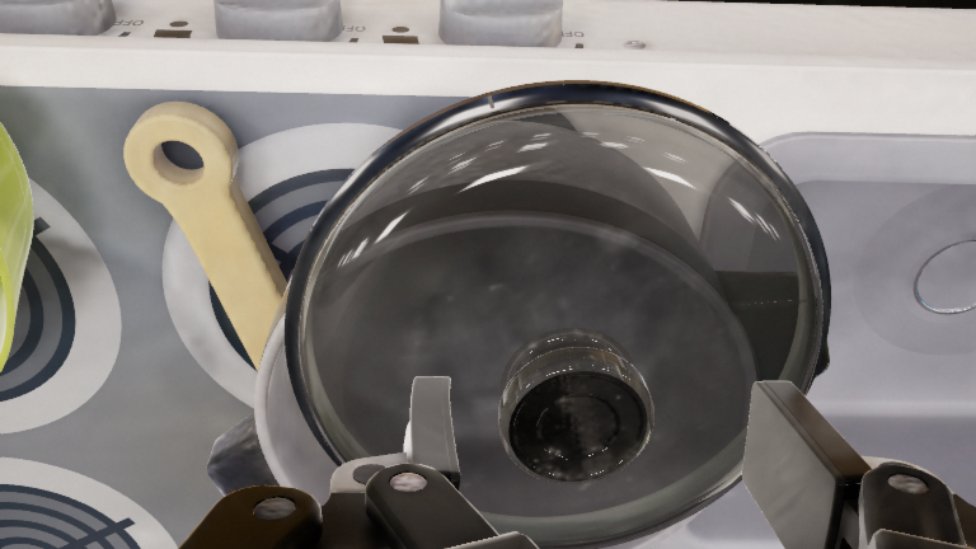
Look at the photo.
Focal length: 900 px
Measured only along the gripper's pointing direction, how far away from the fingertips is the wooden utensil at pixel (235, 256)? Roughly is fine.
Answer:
9 centimetres
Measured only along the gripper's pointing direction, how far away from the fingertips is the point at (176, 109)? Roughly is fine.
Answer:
8 centimetres
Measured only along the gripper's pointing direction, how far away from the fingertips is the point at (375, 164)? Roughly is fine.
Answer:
2 centimetres
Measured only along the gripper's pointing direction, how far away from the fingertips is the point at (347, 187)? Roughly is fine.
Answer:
2 centimetres
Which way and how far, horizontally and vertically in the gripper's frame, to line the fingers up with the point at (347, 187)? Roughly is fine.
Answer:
left: 5 centimetres / up: 4 centimetres
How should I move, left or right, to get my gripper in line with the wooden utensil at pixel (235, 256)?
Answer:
left
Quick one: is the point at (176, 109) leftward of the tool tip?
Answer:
yes
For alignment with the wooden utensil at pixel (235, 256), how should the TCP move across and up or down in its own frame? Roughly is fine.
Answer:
left: 9 centimetres / up: 1 centimetre
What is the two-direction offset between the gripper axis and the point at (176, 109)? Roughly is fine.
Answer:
left: 10 centimetres / up: 5 centimetres
